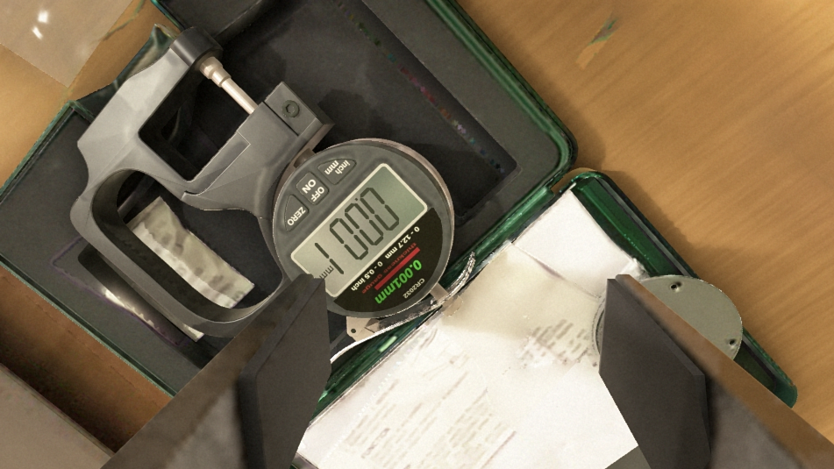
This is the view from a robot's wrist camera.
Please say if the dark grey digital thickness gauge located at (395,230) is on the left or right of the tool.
left

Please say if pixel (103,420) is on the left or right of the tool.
left

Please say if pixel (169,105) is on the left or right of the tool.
left

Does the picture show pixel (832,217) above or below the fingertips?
above

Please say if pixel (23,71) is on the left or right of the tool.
left

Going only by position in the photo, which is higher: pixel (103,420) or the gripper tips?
the gripper tips

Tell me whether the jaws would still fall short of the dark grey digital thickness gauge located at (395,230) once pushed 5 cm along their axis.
no

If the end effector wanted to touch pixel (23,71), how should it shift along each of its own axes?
left 15.7 cm; up 6.9 cm; forward 6.5 cm

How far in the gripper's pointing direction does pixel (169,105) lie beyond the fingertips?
approx. 3.9 cm

